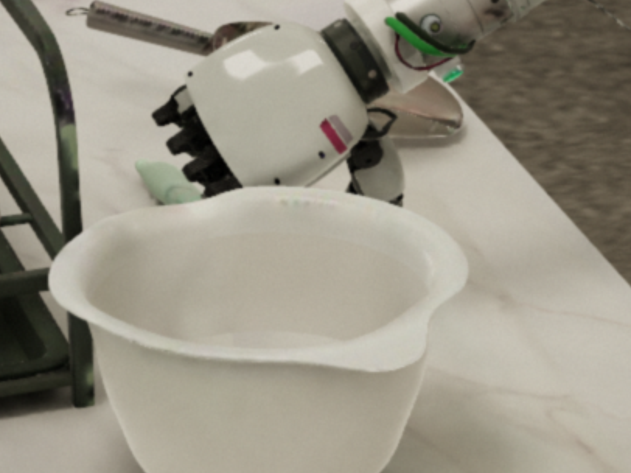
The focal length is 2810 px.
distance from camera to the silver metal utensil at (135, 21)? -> 197cm
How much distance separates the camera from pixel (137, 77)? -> 205cm
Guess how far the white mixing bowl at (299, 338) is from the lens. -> 154cm
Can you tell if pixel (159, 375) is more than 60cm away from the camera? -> yes
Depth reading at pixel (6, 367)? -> 157cm
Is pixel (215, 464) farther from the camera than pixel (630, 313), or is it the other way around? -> pixel (630, 313)
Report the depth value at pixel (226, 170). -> 160cm
